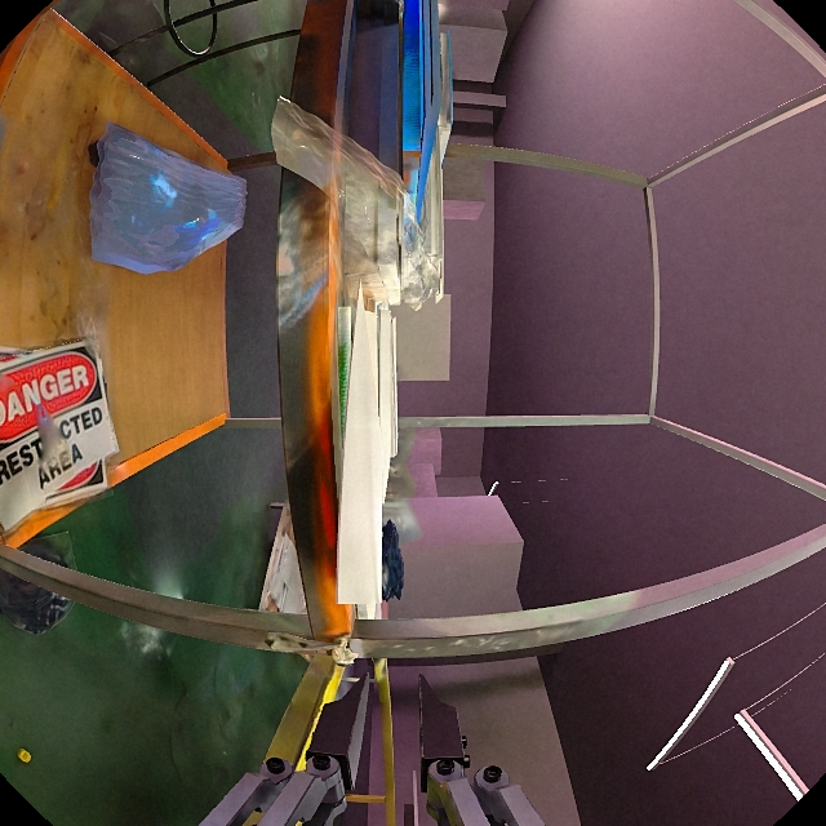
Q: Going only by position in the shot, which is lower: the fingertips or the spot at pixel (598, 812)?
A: The spot at pixel (598, 812).
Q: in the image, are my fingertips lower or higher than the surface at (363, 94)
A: Lower.
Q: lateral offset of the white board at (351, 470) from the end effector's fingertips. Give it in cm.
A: Left by 3.5 cm.
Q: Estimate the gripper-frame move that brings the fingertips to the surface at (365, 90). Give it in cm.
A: Left by 3.7 cm, up by 43.4 cm, forward by 10.3 cm.
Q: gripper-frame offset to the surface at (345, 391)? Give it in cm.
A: Left by 4.4 cm, up by 14.2 cm, forward by 14.2 cm.
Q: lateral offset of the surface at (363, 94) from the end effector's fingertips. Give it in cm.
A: Left by 3.9 cm.
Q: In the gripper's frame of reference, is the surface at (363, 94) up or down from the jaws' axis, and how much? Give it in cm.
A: Up by 42.9 cm.
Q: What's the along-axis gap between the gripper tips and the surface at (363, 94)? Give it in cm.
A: 10.4 cm.
